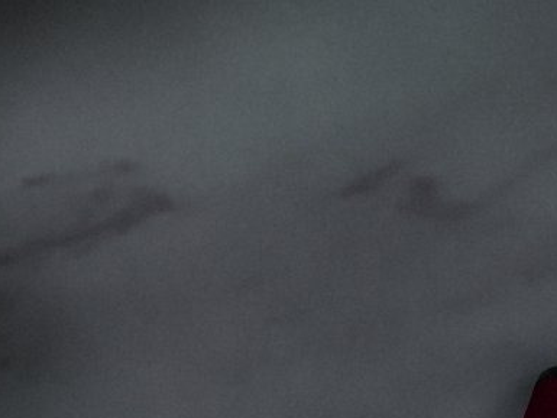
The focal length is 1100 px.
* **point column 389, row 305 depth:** 0.355 meters
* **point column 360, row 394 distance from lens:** 0.344 meters
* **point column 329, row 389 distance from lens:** 0.345 meters
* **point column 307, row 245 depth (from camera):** 0.362 meters
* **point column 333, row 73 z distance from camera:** 0.386 meters
